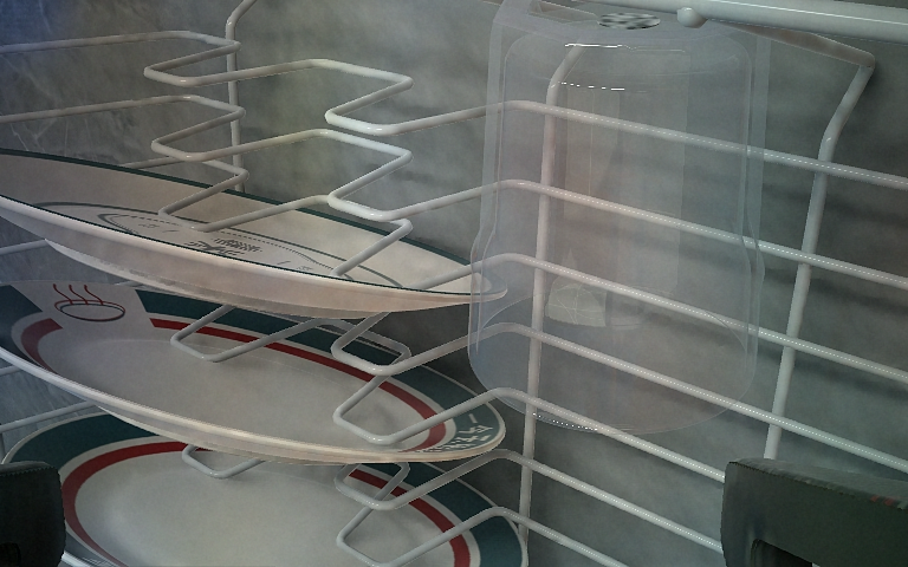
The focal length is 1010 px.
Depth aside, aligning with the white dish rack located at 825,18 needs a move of 6.6cm to the right and 6.4cm up.
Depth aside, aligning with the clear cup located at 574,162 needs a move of 3.4cm to the right and 3.4cm up.
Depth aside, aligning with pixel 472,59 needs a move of 1.4cm to the right and 5.0cm up.
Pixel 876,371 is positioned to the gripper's right.
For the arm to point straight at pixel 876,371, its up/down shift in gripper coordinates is 2.5cm down.
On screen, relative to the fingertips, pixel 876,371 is higher.
